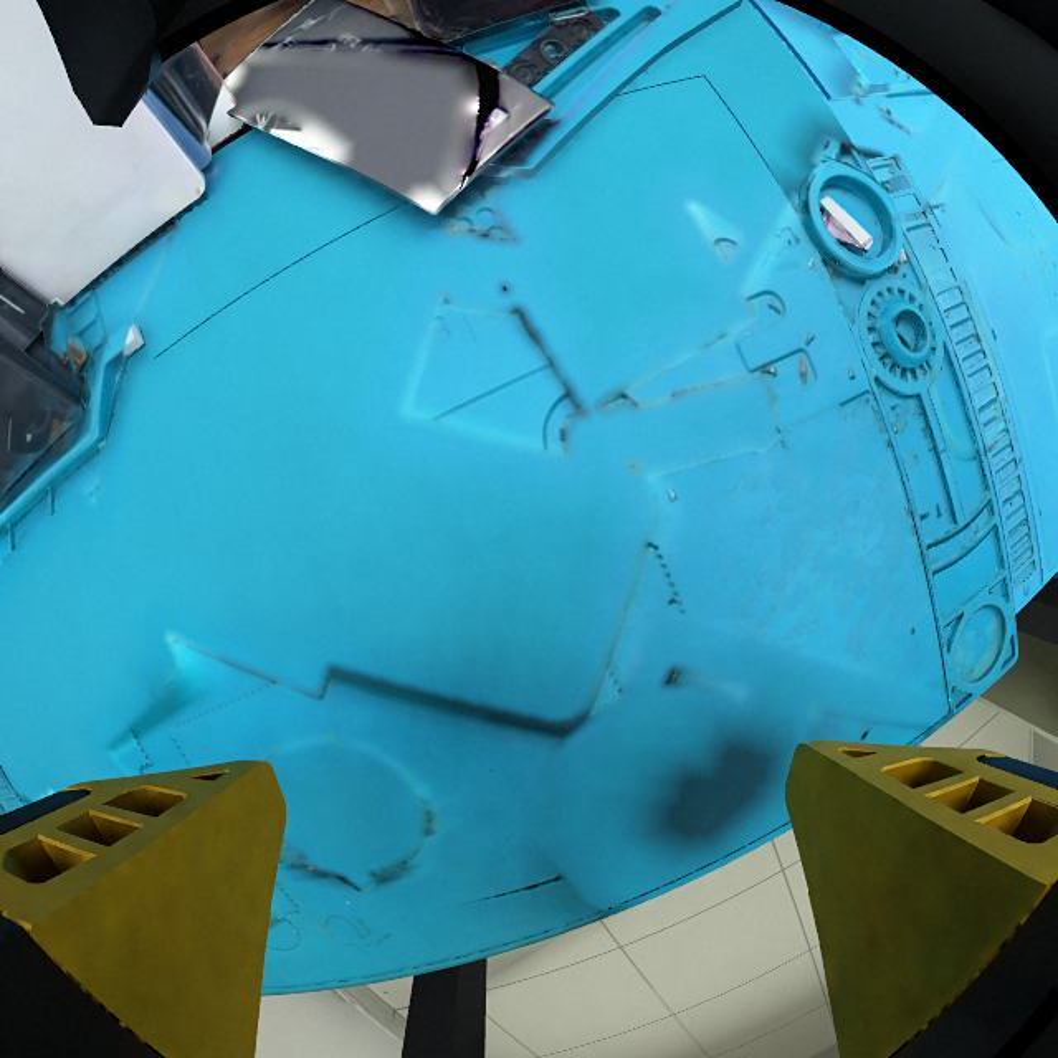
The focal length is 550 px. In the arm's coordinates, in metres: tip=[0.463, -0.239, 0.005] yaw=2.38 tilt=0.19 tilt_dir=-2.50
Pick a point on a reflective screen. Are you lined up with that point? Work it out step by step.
Reflective screen: at (415, 111)
Where the gripper would land: (523, 656)
Gap right in the image ≈ -0.027 m
Gap up in the image ≈ 0.161 m
Image right, in the arm's axes = (cos(yaw), sin(yaw)) = (cos(2.38), sin(2.38)) = (-0.724, 0.690)
Image up, in the arm's axes = (-sin(yaw), cos(yaw)) = (-0.690, -0.724)
Move = gap right · image right + gap up · image up = -0.027 · (-0.724, 0.690) + 0.161 · (-0.690, -0.724) = (-0.092, -0.135) m
New position = tip + move = (0.463, -0.239) + (-0.092, -0.135) = (0.371, -0.374) m
Length of the move = √((-0.092)² + (-0.135)²) = 0.163 m
Lined up (within 0.02 m)? 0.163 ≥ 0.02, so no
